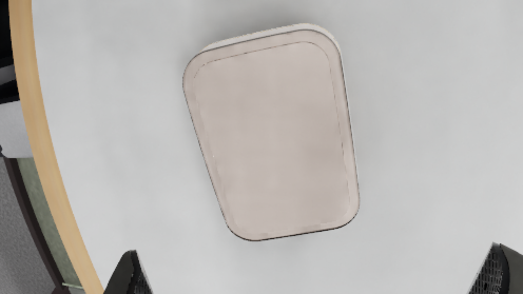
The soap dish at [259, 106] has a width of 88 millimeters.
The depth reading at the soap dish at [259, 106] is 178 millimeters.
